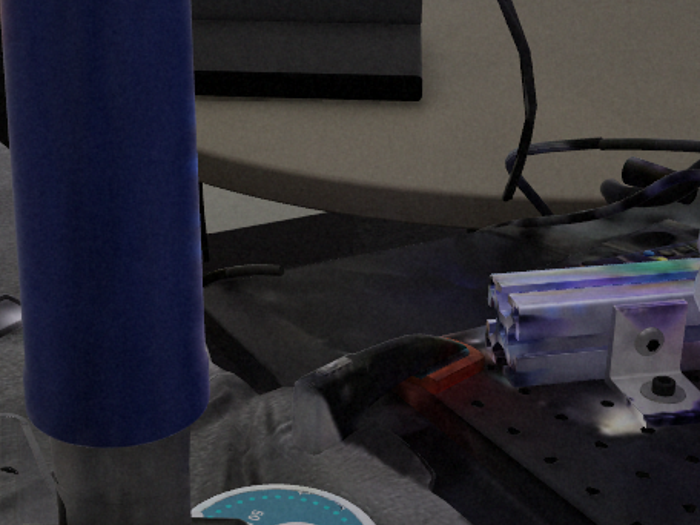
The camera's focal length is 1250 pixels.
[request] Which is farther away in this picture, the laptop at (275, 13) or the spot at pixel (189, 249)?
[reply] laptop at (275, 13)
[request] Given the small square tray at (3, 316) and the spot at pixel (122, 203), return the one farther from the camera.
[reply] small square tray at (3, 316)
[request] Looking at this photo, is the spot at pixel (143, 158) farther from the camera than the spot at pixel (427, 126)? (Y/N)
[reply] N
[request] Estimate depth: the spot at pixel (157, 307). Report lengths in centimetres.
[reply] 10.7
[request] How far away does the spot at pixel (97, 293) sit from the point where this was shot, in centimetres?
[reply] 10.5
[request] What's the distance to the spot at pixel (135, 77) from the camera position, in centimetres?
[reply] 9.9
